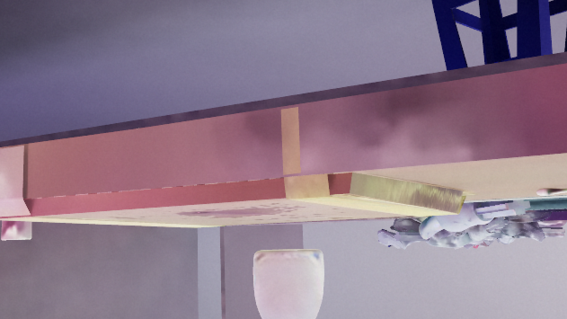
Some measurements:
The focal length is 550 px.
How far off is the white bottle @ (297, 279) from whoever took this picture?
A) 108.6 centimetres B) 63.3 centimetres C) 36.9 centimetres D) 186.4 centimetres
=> C
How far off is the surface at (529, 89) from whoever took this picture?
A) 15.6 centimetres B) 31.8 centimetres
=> A
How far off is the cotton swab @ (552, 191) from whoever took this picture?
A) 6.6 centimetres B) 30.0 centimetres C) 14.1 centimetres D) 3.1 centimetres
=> B
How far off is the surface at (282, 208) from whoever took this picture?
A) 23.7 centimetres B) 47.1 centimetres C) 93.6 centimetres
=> A
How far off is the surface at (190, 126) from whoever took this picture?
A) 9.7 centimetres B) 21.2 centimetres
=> B
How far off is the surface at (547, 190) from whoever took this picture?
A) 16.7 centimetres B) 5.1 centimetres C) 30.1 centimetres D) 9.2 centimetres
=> C
